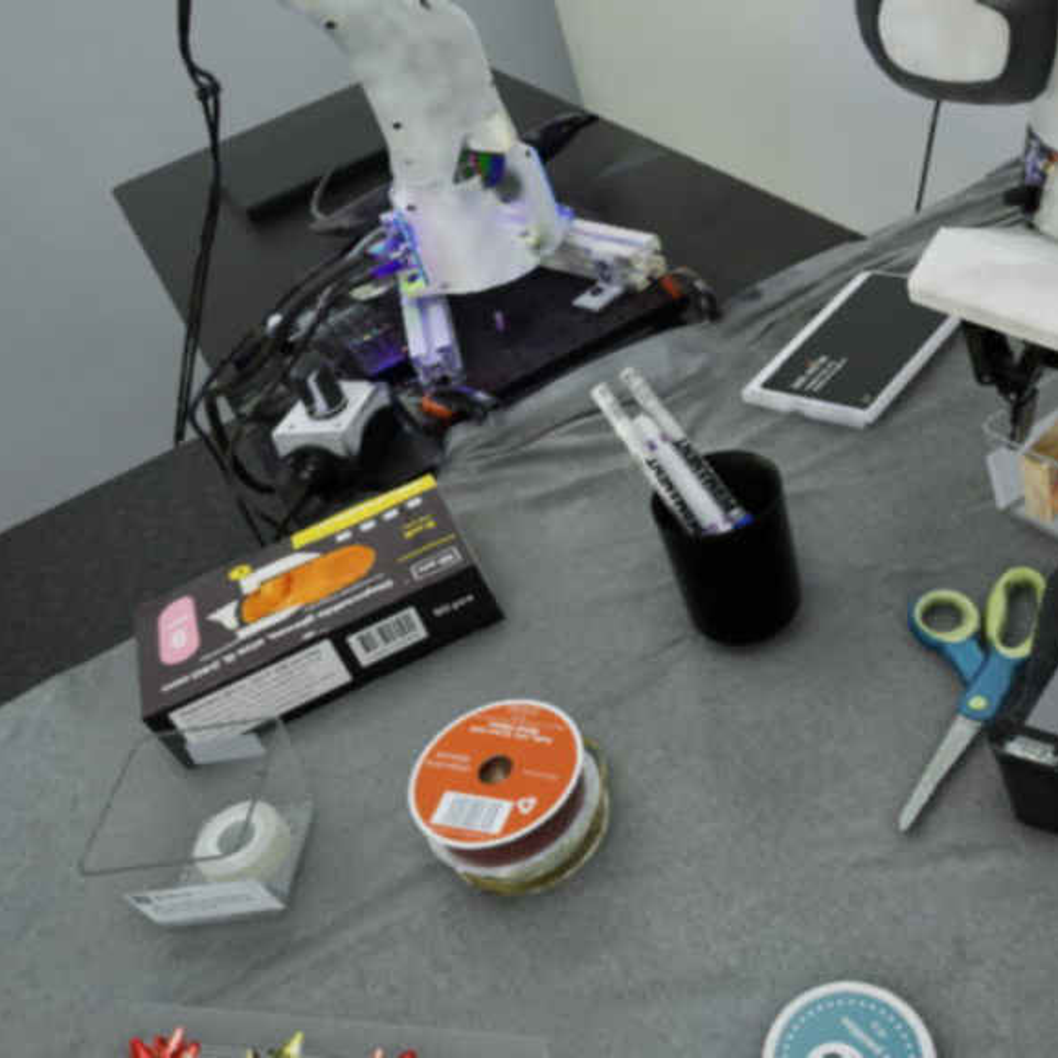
Operator: Tell me how wide the red ribbon spool at pixel [495, 794] is. (Unit: metres) Digits only.
Robot: 0.096
Operator: distance from camera to the black white box at pixel [884, 337]? (Unit: metres) Digits only.
Robot: 0.971
Operator: Checking: how far is the black cup at pixel [763, 572] from my camera right now? (Unit: metres) Digits only.
Robot: 0.720
